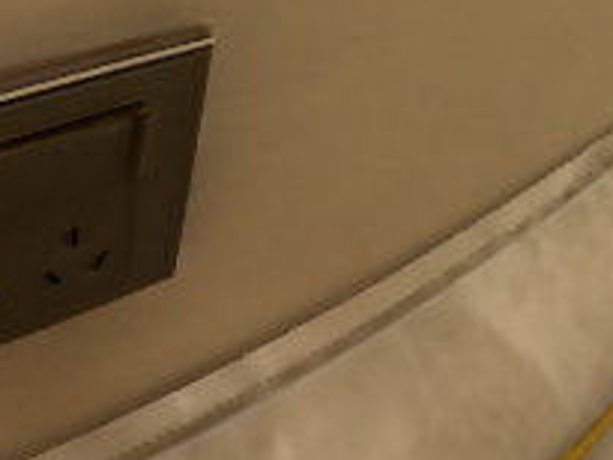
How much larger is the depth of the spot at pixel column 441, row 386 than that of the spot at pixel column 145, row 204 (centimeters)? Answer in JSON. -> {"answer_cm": 18.0}
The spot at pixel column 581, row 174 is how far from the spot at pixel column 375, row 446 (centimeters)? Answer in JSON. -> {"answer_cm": 24.6}
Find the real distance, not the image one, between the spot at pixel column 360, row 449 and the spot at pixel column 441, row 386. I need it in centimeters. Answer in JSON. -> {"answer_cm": 5.8}
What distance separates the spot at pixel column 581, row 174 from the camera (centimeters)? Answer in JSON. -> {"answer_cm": 47.0}
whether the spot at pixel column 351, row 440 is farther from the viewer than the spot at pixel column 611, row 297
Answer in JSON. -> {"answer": false}
